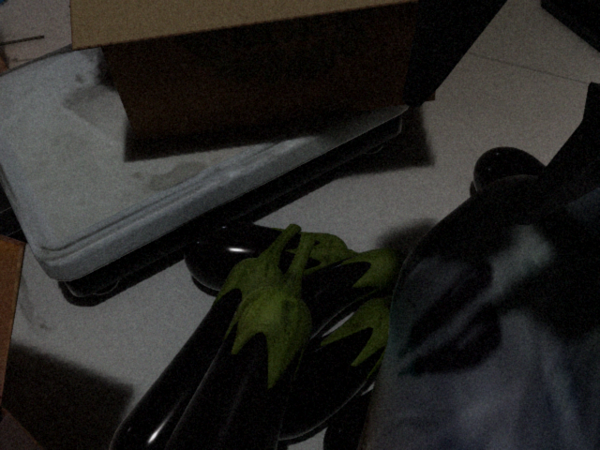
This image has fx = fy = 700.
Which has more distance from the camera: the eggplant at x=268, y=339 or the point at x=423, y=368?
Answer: The eggplant at x=268, y=339.
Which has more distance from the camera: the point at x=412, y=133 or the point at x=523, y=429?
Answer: The point at x=412, y=133.
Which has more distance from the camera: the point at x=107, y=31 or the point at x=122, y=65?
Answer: The point at x=122, y=65.
